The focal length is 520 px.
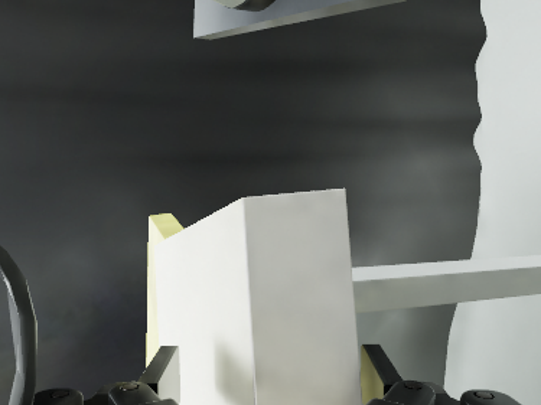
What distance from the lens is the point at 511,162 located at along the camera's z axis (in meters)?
1.03

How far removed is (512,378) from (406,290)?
601mm

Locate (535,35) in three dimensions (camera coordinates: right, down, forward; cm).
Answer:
(49.0, -30.8, 98.6)

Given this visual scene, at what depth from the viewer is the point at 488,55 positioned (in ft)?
3.58

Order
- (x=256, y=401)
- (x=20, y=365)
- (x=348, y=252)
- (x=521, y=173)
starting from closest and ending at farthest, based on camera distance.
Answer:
(x=20, y=365)
(x=256, y=401)
(x=348, y=252)
(x=521, y=173)

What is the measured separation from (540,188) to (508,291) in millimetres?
403

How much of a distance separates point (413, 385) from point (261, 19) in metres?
0.18

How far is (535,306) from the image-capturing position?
97.8cm

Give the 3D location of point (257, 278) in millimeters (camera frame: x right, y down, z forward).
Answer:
(-4, 24, 164)

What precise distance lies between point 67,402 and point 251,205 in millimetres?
78

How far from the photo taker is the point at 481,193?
3.630 ft

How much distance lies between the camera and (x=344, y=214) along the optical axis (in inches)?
7.12

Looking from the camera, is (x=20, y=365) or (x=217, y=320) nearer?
(x=20, y=365)

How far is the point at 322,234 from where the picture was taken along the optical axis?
0.18m

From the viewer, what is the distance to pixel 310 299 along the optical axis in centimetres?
17.0

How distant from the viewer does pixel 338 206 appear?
180 mm

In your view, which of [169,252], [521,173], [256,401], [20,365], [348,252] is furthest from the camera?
[521,173]

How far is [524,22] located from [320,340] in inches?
40.73

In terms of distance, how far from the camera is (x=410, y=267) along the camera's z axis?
0.62 meters

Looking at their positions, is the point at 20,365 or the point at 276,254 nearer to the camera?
the point at 20,365

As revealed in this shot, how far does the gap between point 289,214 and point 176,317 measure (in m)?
0.12

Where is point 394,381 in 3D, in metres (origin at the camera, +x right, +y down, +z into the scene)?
(0.038, 0.055, 0.157)

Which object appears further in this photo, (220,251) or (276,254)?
(220,251)
